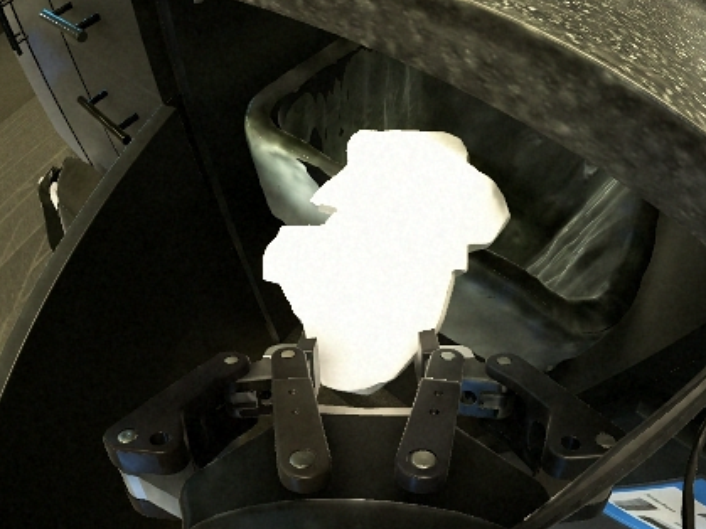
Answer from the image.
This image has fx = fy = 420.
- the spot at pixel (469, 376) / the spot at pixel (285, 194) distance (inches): 11.9
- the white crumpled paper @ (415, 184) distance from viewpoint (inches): 6.2
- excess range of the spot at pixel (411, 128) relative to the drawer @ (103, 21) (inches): 13.6
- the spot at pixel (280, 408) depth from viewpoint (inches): 4.0
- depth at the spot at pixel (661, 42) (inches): 4.2
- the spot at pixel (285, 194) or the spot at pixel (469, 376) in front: spot at pixel (469, 376)
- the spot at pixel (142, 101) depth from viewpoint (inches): 15.3
